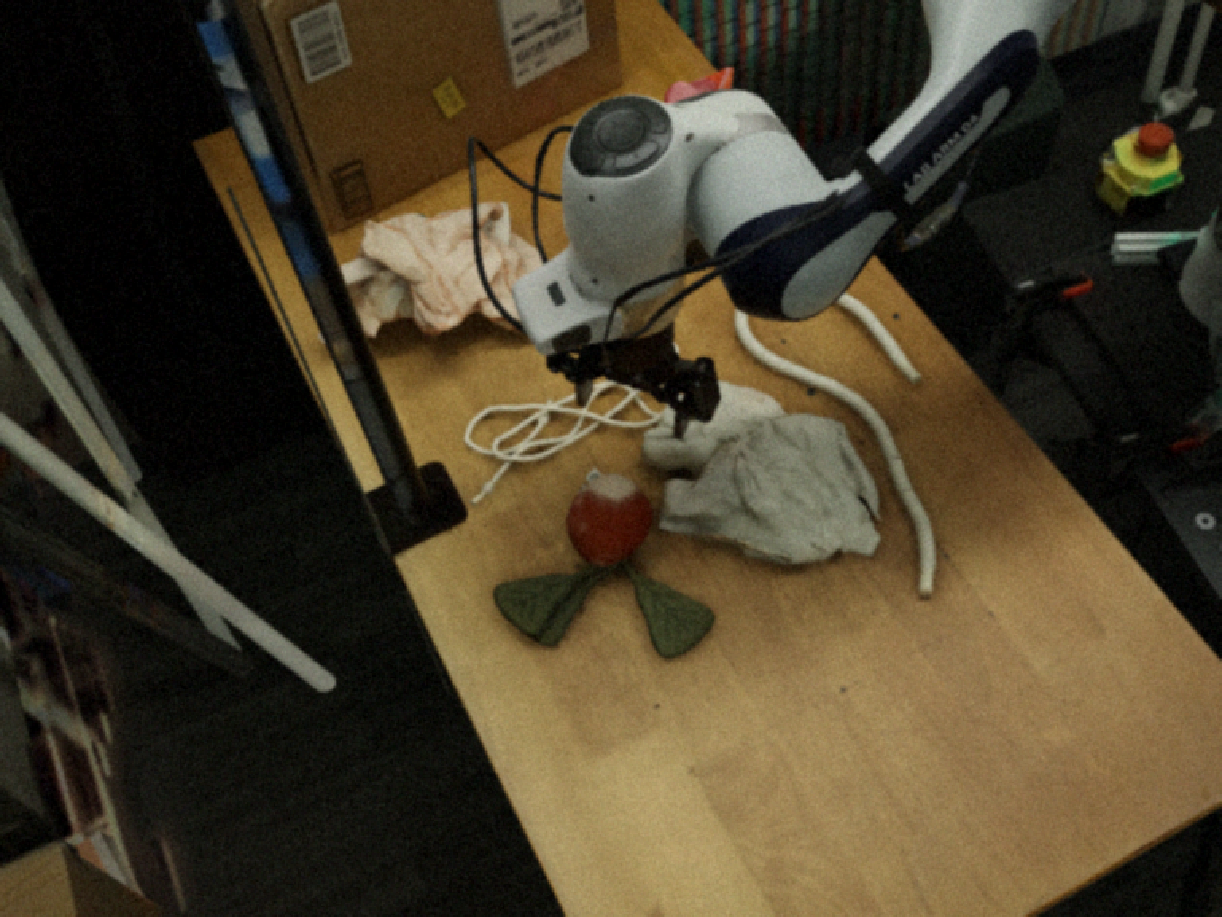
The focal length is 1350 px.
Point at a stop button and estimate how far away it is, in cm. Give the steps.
Location: (1136, 158)
Opposite edges: (1093, 188), (1182, 158)
Apparent span = sqrt((1182 - 1093)^2 + (188 - 158)^2) = 94 px
Physical span: about 10.5 cm
Distance = focal length * physical span / apparent span = 1350 * 10.5 / 94 = 150.8 cm
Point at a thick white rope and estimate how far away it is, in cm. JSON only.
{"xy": [925, 540], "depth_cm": 122.8}
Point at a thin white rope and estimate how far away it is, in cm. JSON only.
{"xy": [584, 413], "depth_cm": 133.7}
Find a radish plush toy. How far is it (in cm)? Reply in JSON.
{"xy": [538, 613], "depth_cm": 120.8}
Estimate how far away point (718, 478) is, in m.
1.243
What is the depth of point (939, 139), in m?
0.889
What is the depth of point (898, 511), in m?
1.264
